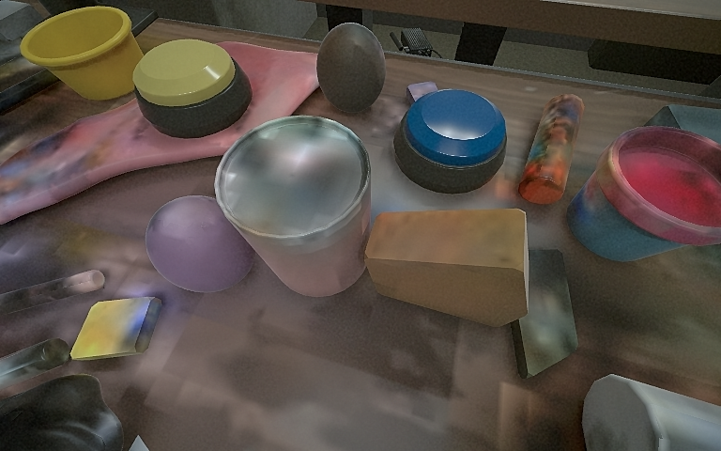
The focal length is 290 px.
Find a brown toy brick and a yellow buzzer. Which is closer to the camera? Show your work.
Brown toy brick: pixel (470, 259), depth ≈ 10.7 cm
Yellow buzzer: pixel (190, 99), depth ≈ 19.5 cm
Compare the depths: 10.7 < 19.5
Answer: brown toy brick
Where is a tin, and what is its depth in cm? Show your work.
Pixel: (313, 196)
Edges: (253, 248), (365, 150)
Apparent span = √((365 - 253)² + (248 - 150)²) = 149 px
True span ≈ 6.2 cm
Depth = focal length × true span / apparent span = 290 × 6.2 / 149 = 12.1 cm
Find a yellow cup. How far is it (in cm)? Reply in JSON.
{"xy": [96, 53], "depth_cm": 23.3}
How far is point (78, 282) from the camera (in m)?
0.171
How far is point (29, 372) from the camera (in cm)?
14.9
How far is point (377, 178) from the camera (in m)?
0.217
